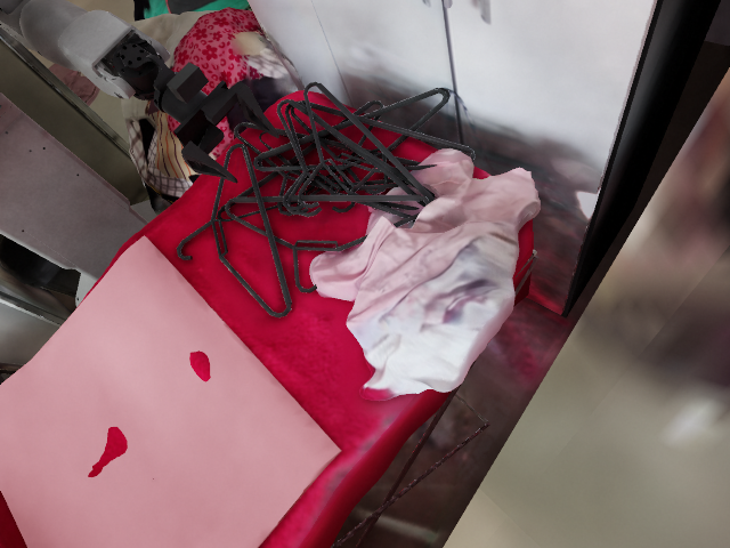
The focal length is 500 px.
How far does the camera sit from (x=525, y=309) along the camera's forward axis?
4.874 feet

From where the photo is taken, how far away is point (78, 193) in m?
0.93

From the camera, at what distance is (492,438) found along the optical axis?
1357 mm

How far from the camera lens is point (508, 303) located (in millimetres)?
616

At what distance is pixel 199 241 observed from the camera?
0.82 m

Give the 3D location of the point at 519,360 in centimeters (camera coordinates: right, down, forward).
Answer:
(44.5, 24.8, 142.8)

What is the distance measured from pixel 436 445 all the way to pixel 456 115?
0.90 metres

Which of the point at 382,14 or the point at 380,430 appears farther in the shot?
the point at 382,14

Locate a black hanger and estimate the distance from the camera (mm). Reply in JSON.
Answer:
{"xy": [258, 299], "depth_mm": 736}

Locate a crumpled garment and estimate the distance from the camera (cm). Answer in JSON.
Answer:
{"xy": [448, 280], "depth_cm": 61.4}

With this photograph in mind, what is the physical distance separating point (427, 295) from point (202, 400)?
346 mm

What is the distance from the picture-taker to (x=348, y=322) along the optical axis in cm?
64.2

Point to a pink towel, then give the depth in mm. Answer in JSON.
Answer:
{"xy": [246, 464], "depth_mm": 634}

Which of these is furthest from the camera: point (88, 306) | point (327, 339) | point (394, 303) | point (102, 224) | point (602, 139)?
point (102, 224)

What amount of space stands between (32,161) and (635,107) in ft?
3.17

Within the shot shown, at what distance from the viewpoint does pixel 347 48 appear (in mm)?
959

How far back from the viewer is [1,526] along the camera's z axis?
700mm

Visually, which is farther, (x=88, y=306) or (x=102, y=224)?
(x=102, y=224)

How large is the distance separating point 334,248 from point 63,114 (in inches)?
55.42

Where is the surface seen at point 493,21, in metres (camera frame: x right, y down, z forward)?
(0.176, -0.347, 0.682)
